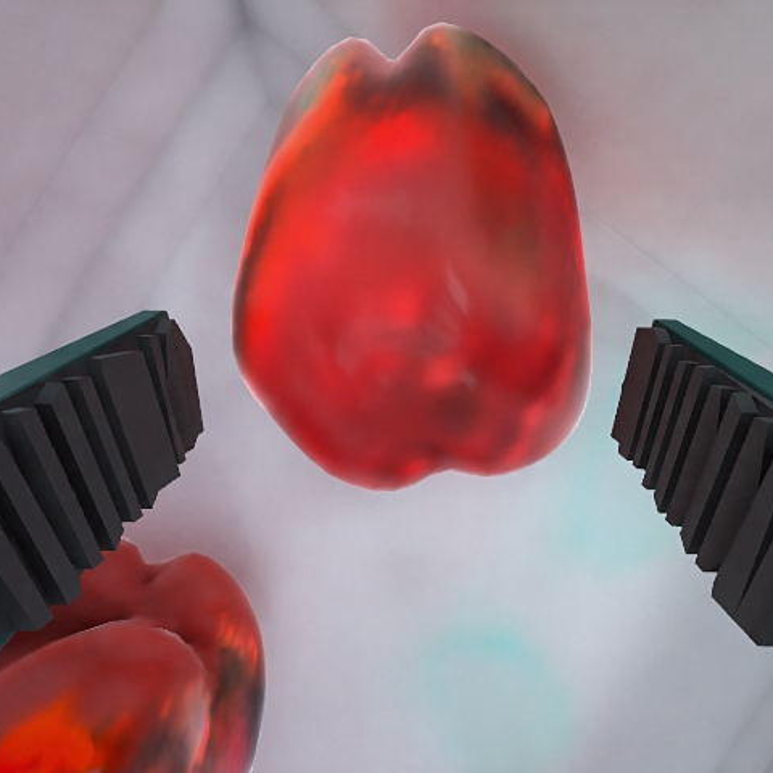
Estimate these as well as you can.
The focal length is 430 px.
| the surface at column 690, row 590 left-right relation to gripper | Right. |
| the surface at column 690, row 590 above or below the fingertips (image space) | Below. |
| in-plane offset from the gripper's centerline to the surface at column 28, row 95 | Left by 0.072 m and up by 0.047 m. |
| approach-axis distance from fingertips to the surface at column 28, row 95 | 0.025 m. |
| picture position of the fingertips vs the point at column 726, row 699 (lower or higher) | Higher. |
